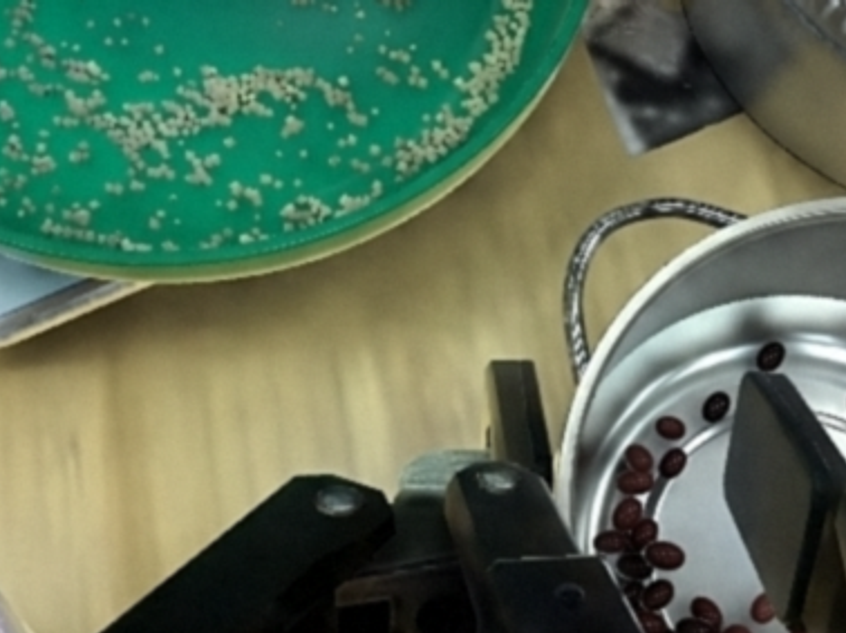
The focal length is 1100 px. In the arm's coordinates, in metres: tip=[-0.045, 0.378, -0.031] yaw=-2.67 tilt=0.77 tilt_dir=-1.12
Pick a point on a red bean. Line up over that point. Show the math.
Red bean: pixel (627, 508)
Spot straight below the gripper: (565, 519)
Error right in the picture ≈ 0.013 m
Error up in the picture ≈ 0.002 m
Picture right, in the arm's axes = (cos(yaw), sin(yaw)) = (cos(-2.67), sin(-2.67)) = (-0.891, -0.454)
Picture up, in the arm's axes = (-sin(yaw), cos(yaw)) = (0.454, -0.891)
Move = error right × picture right + error up × picture up = 0.013 × (-0.891, -0.454) + 0.002 × (0.454, -0.891) = (-0.011, -0.008) m
New position = tip + move = (-0.045, 0.378) + (-0.011, -0.008) = (-0.056, 0.370) m
Length of the move = √((-0.011)² + (-0.008)²) = 0.014 m
Already lined up (within 0.02 m)? 0.014 < 0.02, so yes
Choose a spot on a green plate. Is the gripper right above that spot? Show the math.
Green plate: pixel (450, 34)
Spot straight below the gripper: (565, 519)
Error right in the picture ≈ -0.030 m
Error up in the picture ≈ 0.108 m
Picture right, in the arm's axes = (cos(yaw), sin(yaw)) = (cos(-2.67), sin(-2.67)) = (-0.891, -0.454)
Picture up, in the arm's axes = (-sin(yaw), cos(yaw)) = (0.454, -0.891)
Move = error right × picture right + error up × picture up = -0.030 × (-0.891, -0.454) + 0.108 × (0.454, -0.891) = (0.076, -0.083) m
New position = tip + move = (-0.045, 0.378) + (0.076, -0.083) = (0.031, 0.295) m
Length of the move = √(0.076² + (-0.083)²) = 0.113 m
Lined up (within 0.02 m)? 0.113 ≥ 0.02, so no
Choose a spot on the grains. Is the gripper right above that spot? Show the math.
Grains: pixel (135, 144)
Spot straight below the gripper: (565, 519)
Error right in the picture ≈ -0.098 m
Error up in the picture ≈ 0.074 m
Picture right, in the arm's axes = (cos(yaw), sin(yaw)) = (cos(-2.67), sin(-2.67)) = (-0.891, -0.454)
Picture up, in the arm's axes = (-sin(yaw), cos(yaw)) = (0.454, -0.891)
Move = error right × picture right + error up × picture up = -0.098 × (-0.891, -0.454) + 0.074 × (0.454, -0.891) = (0.121, -0.021) m
New position = tip + move = (-0.045, 0.378) + (0.121, -0.021) = (0.076, 0.357) m
Length of the move = √(0.121² + (-0.021)²) = 0.123 m
Lined up (within 0.02 m)? 0.123 ≥ 0.02, so no
